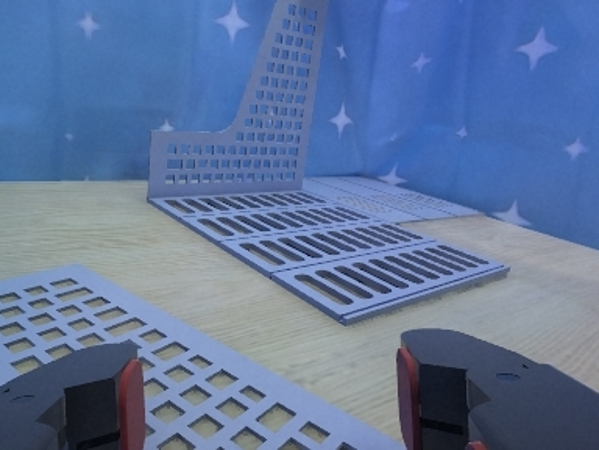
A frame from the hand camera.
Seen from the camera, the slotted rectangular panel at 359,228 lies at a depth of 21.7 inches.
Relative to the camera, the spot at pixel 415,292 sits at a depth of 15.1 inches.
Seen from the camera, the spot at pixel 378,188 lies at a depth of 33.8 inches.
